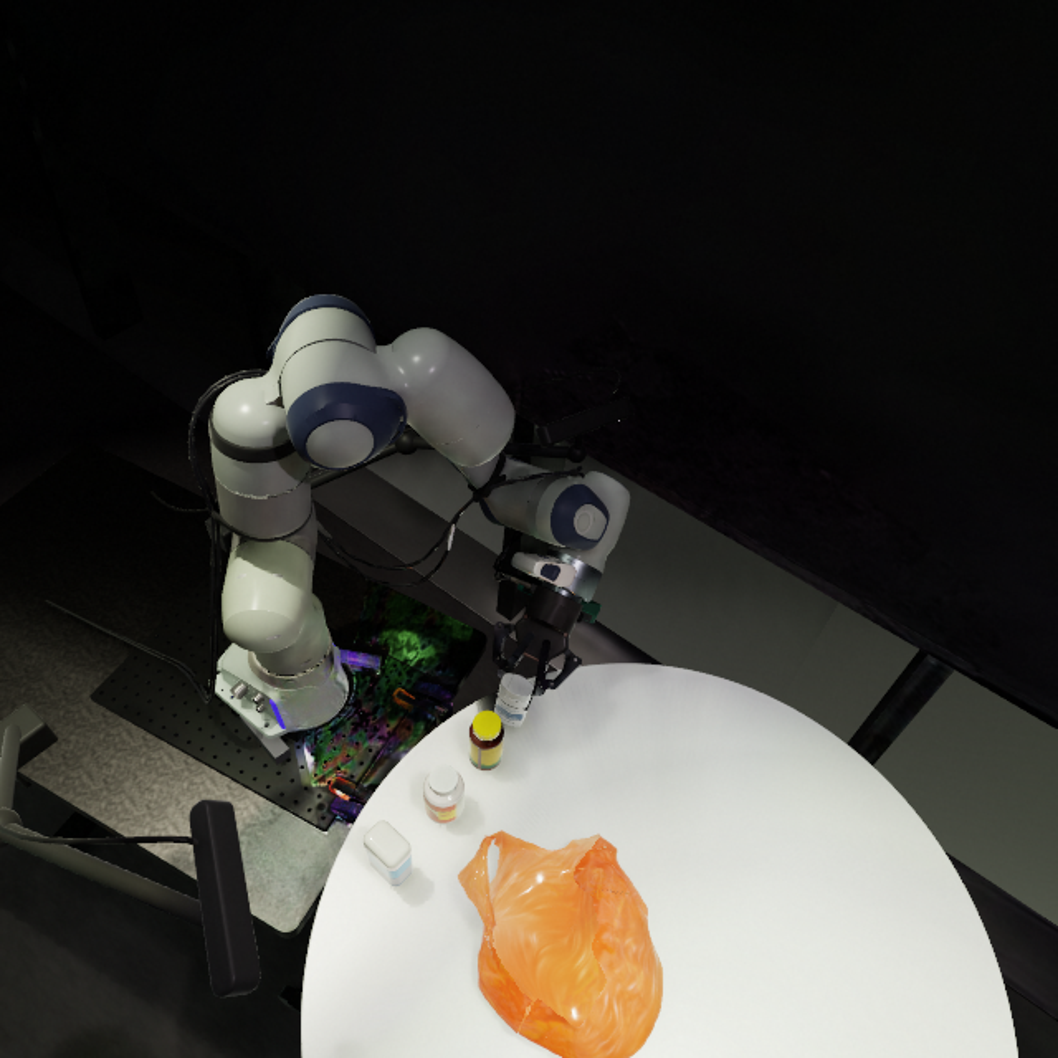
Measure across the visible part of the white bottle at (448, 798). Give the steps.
Actual size ≈ 5.6 cm
Edges: (423, 798), (464, 798)
Apparent size = 464 − 423 = 41 px
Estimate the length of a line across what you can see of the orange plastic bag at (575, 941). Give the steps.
Actual size ≈ 21.4 cm
Edges: (478, 960), (647, 928)
Apparent size = √((647 − 478)² + (960 − 928)²) = 172 px
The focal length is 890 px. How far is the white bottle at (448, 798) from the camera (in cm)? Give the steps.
Distance from the camera = focal length × actual size ÷ apparent size = 890 × 5.6 ÷ 41 = 121.6 cm
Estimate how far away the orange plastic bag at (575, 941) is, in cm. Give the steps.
Distance from the camera = focal length × actual size ÷ apparent size = 890 × 21.4 ÷ 172 = 110.7 cm
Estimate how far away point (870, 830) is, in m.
1.280
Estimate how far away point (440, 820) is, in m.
1.235
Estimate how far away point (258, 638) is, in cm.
110.3
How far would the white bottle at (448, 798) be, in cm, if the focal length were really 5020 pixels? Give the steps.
Distance from the camera = focal length × actual size ÷ apparent size = 5020 × 5.6 ÷ 41 = 685.7 cm
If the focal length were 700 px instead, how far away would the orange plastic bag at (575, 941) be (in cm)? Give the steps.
Distance from the camera = focal length × actual size ÷ apparent size = 700 × 21.4 ÷ 172 = 87.1 cm
